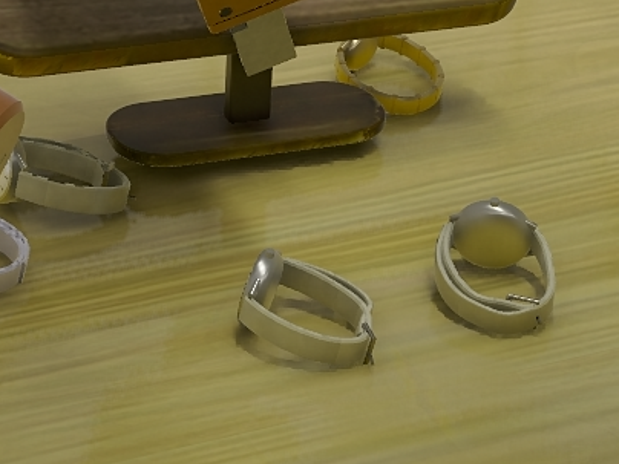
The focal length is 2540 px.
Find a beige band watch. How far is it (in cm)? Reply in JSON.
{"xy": [316, 348], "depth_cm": 99.7}
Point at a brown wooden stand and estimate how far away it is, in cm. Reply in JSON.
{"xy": [16, 16], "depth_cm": 108.9}
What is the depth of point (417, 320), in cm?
103.7
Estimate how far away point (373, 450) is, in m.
0.954
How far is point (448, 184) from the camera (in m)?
1.139
